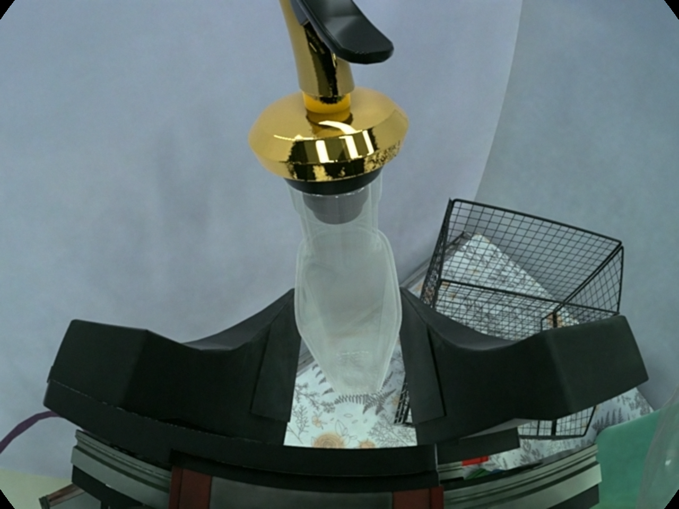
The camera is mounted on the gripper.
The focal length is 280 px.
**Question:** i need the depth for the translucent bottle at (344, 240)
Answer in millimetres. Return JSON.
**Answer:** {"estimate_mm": 83}

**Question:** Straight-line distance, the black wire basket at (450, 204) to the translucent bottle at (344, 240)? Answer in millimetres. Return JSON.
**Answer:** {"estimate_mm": 242}

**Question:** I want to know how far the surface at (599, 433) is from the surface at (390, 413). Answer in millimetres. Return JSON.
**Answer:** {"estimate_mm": 400}

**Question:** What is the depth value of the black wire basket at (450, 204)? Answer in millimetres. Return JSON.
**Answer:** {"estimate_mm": 287}

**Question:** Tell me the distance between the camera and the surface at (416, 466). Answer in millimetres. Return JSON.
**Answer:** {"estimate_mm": 22}

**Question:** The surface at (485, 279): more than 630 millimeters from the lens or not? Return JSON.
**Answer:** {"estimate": false}

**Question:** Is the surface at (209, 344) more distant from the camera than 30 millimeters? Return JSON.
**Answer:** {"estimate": true}

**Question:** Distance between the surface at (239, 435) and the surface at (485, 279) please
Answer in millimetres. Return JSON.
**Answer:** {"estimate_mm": 520}

